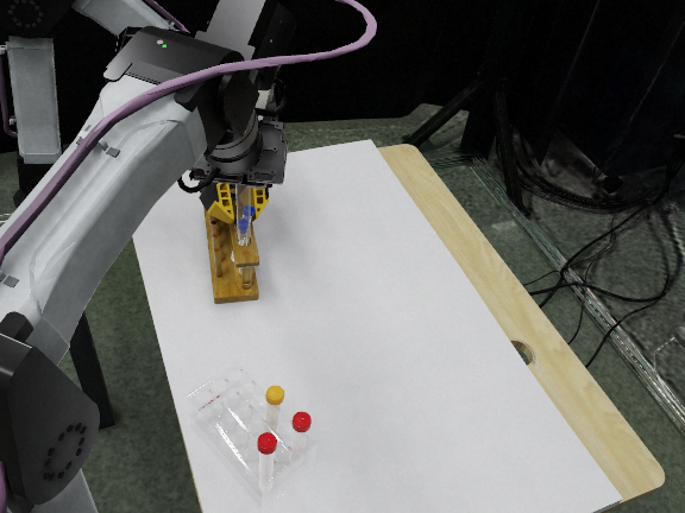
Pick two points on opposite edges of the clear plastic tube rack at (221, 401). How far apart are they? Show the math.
True span: about 16.6 cm
Opposite edges: (207, 380), (296, 485)
Span in the image = sqrt((296 - 207)^2 + (485 - 380)^2) = 138 px
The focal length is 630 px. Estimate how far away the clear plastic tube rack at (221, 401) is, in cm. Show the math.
Depth = focal length * true span / span in the image = 630 * 16.6 / 138 = 75.8 cm
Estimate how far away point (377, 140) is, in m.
2.333
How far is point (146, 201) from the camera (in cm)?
39.9
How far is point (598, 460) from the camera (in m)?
0.855
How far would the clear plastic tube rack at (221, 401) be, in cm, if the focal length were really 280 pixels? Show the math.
Depth = focal length * true span / span in the image = 280 * 16.6 / 138 = 33.7 cm
